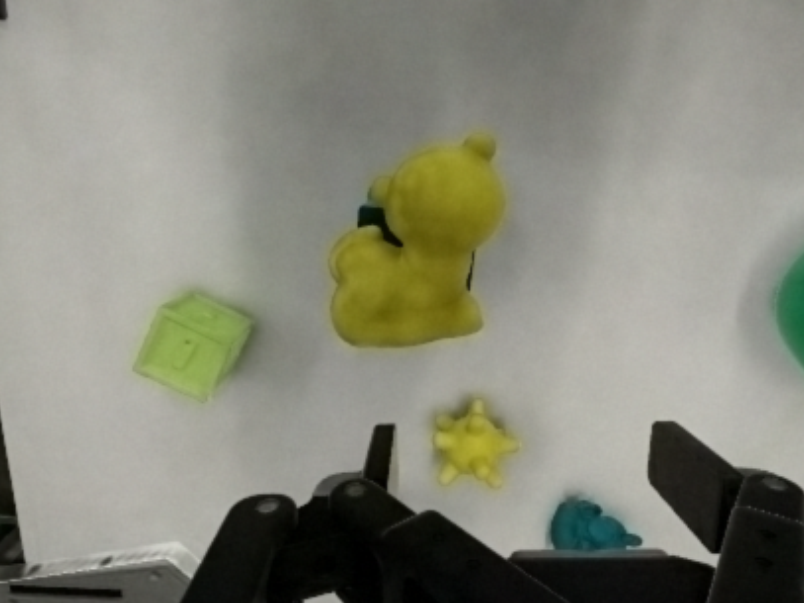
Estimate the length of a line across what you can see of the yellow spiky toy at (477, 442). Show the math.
Real size ≈ 7.0 cm
Opposite edges: (432, 439), (521, 446)
Size in pixels = √((521 − 432)² + (446 − 439)²) = 89 px
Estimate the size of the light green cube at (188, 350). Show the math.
Real size ≈ 7.3 cm
Opposite edges: (171, 387), (213, 300)
Size in pixels = √((213 − 171)² + (387 − 300)²) = 97 px
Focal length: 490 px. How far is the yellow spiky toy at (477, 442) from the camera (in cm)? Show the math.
Depth = focal length × real size / size in pixels = 490 × 7.0 / 89 = 38.5 cm
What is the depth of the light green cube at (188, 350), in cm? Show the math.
Depth = focal length × real size / size in pixels = 490 × 7.3 / 97 = 36.9 cm
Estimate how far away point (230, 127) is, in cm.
34.4
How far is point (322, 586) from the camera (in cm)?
10.7
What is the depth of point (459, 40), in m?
0.33
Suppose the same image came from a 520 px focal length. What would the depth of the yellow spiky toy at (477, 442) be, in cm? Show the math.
Depth = focal length × real size / size in pixels = 520 × 7.0 / 89 = 40.9 cm
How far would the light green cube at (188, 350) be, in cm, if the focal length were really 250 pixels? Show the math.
Depth = focal length × real size / size in pixels = 250 × 7.3 / 97 = 18.8 cm
